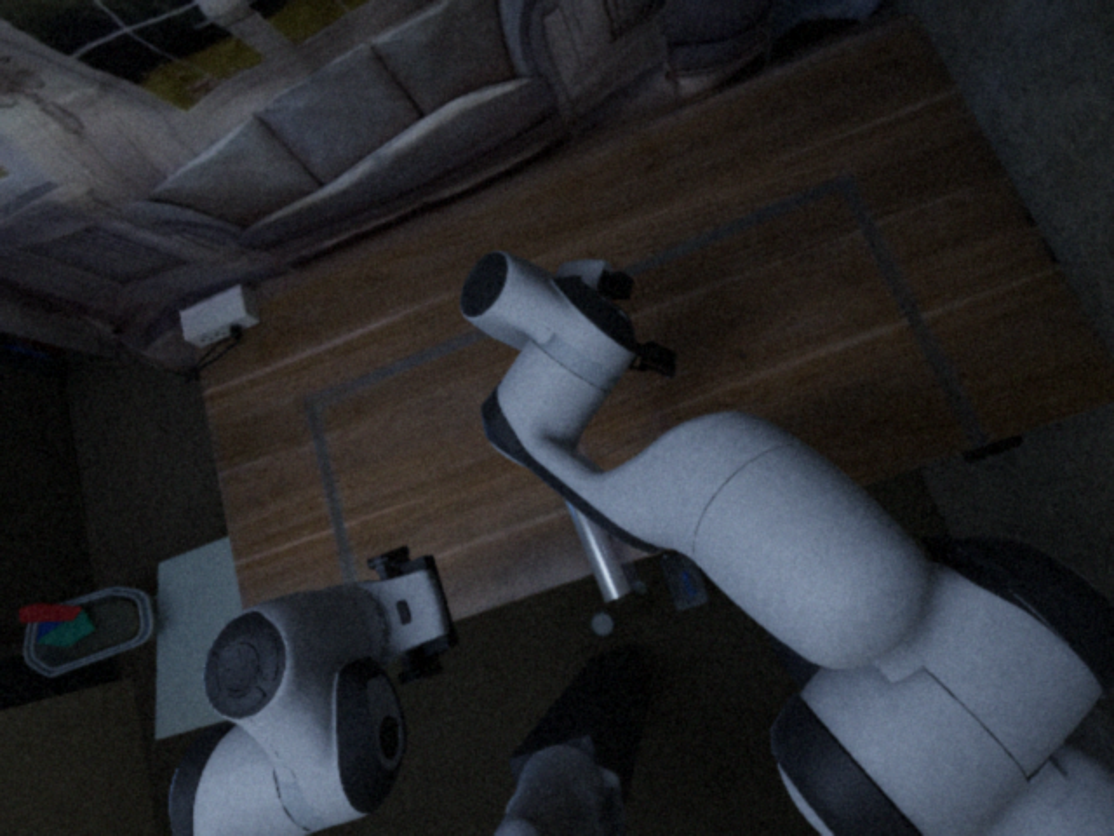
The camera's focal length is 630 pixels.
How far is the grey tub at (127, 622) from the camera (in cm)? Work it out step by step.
Actual size: about 18.2 cm
Edge pixels: (84, 595), (97, 660)
Apparent size = sqrt((97 - 84)^2 + (660 - 595)^2) = 66 px
Depth = focal length * actual size / apparent size = 630 * 18.2 / 66 = 173.7 cm
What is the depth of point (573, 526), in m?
1.060
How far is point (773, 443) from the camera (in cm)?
40.2
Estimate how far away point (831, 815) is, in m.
0.354
